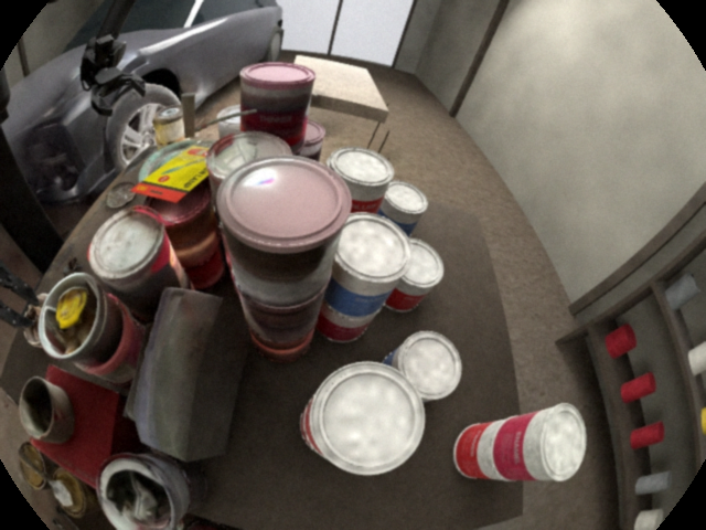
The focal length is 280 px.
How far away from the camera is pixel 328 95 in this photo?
126.1cm

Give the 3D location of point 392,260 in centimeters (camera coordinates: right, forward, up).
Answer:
(4.8, 34.0, 0.6)

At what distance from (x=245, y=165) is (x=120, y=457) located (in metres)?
0.343

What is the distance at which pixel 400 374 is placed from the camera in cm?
25.6

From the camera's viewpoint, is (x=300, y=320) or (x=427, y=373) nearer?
(x=300, y=320)

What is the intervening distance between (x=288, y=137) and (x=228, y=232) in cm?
23.7

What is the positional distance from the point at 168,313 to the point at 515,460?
1.515ft

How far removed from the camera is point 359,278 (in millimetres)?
311

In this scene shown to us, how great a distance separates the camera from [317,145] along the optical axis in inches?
19.52

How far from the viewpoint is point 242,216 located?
193 millimetres

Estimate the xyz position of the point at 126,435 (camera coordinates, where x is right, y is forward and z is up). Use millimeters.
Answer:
(-311, 238, -234)

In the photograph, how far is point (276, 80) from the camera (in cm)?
30.3

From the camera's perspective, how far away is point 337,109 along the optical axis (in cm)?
131.2

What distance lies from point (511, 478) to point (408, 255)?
0.368 meters

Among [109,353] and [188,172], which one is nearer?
[109,353]

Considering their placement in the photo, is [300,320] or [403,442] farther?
[300,320]

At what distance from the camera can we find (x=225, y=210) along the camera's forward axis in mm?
192
